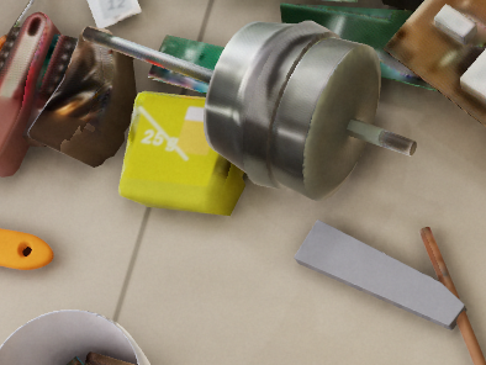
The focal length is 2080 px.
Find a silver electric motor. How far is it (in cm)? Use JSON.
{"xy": [271, 85], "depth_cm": 96.8}
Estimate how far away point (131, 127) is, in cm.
105.0
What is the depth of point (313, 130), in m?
0.966
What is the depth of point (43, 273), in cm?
105.4
